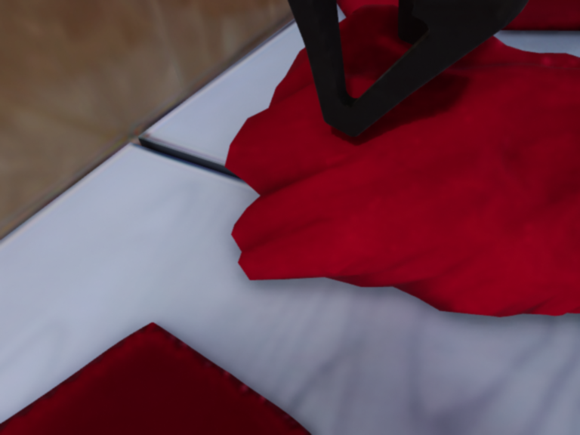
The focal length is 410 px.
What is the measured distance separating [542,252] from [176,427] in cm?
15.6

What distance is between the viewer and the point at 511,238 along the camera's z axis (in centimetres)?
16.1

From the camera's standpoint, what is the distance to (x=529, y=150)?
0.174 metres

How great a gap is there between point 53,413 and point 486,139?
0.206 meters

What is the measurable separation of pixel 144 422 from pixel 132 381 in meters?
0.019

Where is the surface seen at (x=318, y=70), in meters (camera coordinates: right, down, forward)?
(0.010, -0.050, 0.138)

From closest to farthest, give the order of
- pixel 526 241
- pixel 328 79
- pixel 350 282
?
pixel 328 79 < pixel 526 241 < pixel 350 282

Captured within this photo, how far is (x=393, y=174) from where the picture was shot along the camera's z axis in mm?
171

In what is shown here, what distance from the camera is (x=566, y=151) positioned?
174 millimetres

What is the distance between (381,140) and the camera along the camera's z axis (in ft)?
0.571

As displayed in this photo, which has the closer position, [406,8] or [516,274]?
[516,274]

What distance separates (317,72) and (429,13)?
0.166 feet

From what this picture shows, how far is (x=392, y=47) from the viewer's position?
0.670 ft

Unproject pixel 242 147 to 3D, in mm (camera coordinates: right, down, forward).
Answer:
(-25, -37, 216)

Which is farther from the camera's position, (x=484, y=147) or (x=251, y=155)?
(x=251, y=155)

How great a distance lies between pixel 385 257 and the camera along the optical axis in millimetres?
166

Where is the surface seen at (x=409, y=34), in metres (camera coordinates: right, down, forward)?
(0.057, -0.088, 0.195)

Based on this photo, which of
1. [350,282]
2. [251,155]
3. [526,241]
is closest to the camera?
[526,241]

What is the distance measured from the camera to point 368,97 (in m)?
0.134

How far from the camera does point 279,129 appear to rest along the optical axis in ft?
0.652

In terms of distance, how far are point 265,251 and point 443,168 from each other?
85mm

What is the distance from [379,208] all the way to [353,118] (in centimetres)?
4.1

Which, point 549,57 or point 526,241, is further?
point 549,57
